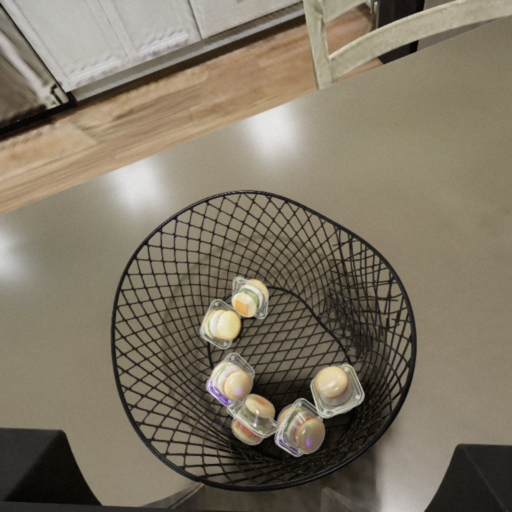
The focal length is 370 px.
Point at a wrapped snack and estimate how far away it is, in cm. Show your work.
Location: (246, 297)
Endpoints: (248, 317), (251, 278)
Size in pixels = sqrt((251 - 248)^2 + (317 - 278)^2) = 39 px
Real size: about 3.4 cm
Depth = focal length * real size / size in pixels = 370 * 3.4 / 39 = 32.3 cm
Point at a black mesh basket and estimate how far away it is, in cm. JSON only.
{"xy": [199, 479], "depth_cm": 18.7}
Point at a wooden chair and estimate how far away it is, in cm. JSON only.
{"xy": [375, 39], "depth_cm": 66.2}
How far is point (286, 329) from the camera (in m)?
0.331
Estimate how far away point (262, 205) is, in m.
0.410
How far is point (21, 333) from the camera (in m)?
0.390
